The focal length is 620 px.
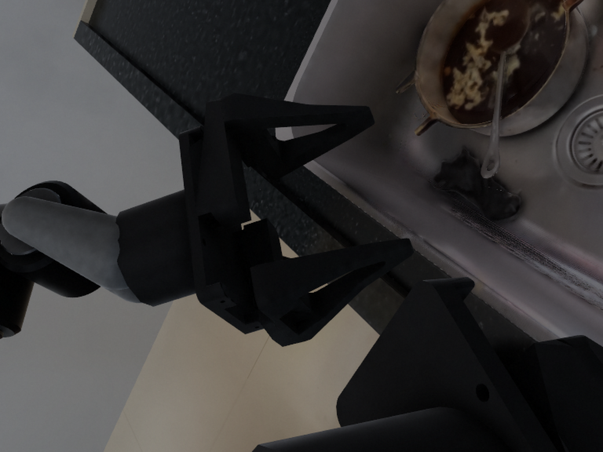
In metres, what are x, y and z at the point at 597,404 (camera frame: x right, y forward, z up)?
(0.065, 0.137, -0.039)

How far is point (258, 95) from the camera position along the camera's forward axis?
91.8 centimetres

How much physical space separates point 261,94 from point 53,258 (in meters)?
0.616

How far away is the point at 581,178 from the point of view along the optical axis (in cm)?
75.7

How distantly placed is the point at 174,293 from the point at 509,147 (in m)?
0.625

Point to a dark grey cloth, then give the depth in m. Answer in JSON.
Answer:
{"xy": [465, 171], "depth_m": 0.866}

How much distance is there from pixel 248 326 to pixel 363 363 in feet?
0.543

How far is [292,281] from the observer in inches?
11.24

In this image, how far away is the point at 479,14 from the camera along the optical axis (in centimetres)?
87.2

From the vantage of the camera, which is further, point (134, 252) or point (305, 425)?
point (305, 425)

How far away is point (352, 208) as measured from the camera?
72.7 centimetres

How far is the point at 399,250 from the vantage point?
0.986ft

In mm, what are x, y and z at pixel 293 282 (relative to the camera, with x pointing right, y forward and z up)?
(-4, 285, -26)

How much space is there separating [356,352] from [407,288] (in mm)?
1279

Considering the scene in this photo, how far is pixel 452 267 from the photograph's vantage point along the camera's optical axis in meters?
0.606

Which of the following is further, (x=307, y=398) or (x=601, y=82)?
(x=307, y=398)

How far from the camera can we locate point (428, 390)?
0.151 meters

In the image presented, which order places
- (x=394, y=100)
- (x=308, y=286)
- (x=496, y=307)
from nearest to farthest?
(x=308, y=286)
(x=496, y=307)
(x=394, y=100)

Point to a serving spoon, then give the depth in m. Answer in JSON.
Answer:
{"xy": [495, 158], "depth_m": 0.723}
